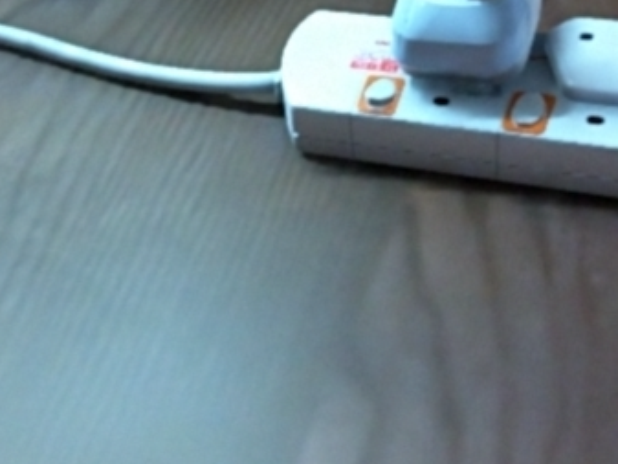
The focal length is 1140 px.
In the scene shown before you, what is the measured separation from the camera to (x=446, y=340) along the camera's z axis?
1.193ft

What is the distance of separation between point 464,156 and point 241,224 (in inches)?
3.31

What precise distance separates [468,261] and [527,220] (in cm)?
2.8

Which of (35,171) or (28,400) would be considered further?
(35,171)

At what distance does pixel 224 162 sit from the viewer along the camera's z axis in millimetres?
439

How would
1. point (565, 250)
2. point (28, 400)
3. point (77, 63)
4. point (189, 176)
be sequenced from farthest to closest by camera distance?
point (77, 63), point (189, 176), point (565, 250), point (28, 400)

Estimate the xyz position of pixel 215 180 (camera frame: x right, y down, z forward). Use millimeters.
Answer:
(-36, -20, 432)

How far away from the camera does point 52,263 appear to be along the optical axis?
406 millimetres

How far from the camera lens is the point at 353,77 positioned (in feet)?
1.40

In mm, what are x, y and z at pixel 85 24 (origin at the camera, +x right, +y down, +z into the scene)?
(-105, -97, 524)

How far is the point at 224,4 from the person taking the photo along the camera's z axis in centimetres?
52.4

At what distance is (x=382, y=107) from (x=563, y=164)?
67mm

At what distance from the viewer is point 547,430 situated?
0.34 metres

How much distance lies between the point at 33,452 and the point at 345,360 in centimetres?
10.0

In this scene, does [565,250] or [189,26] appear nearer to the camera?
[565,250]

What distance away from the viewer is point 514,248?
1.281 feet

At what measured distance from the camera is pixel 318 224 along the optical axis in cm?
40.8

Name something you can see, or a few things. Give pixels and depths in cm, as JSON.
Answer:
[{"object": "white cord", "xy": [61, 50], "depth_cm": 49.4}, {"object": "usb charger block", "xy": [496, 26], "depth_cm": 39.2}]
